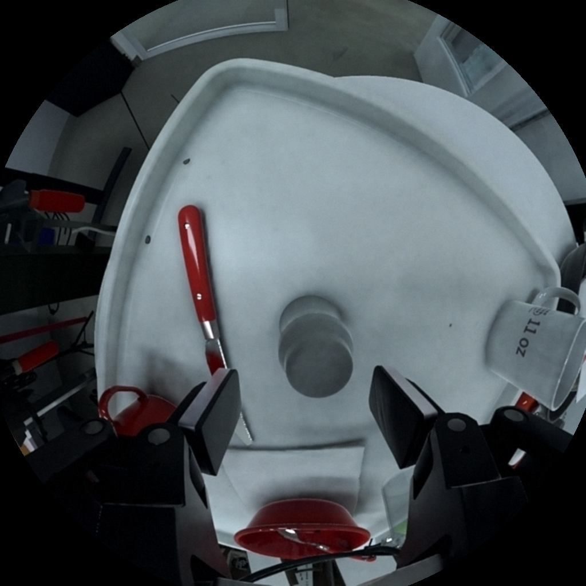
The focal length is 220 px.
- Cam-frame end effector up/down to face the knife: Up
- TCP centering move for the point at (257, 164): Left 1.2 in, up 4.8 in
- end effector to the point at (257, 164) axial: 2.8 in
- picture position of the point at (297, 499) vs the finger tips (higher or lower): Lower
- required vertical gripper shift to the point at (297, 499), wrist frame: Down 8.4 in
